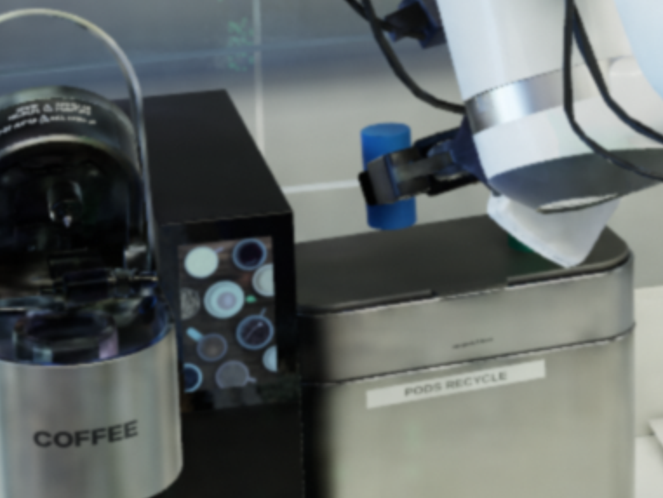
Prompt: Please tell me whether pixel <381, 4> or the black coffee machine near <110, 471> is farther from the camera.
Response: pixel <381, 4>

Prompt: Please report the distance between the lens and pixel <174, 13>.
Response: approximately 2.53 meters

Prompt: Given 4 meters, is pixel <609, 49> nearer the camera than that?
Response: yes

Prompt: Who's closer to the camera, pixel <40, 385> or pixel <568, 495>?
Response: pixel <40, 385>

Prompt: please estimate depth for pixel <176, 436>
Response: approximately 2.16 meters

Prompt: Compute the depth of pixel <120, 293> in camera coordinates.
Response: approximately 2.16 meters

